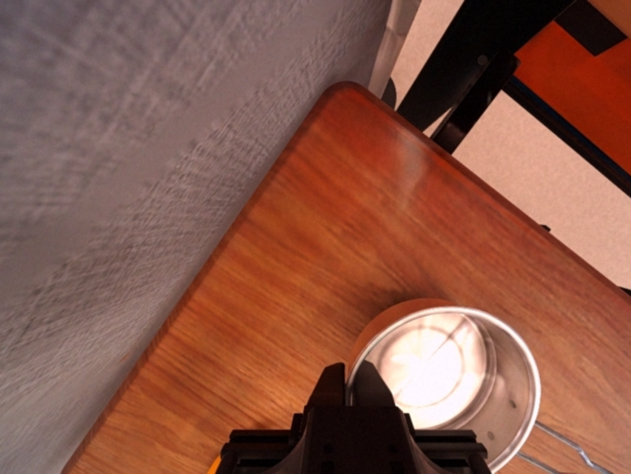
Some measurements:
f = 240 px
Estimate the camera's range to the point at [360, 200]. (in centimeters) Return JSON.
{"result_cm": 16.3}
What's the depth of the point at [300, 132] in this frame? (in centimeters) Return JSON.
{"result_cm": 16.5}
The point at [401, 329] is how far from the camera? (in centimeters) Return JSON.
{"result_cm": 13.9}
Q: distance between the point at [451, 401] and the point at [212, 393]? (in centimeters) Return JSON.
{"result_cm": 16.8}
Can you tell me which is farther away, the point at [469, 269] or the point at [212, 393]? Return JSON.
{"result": "point at [212, 393]"}
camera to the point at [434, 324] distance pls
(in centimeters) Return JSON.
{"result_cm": 13.8}
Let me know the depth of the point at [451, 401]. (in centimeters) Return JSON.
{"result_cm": 14.3}
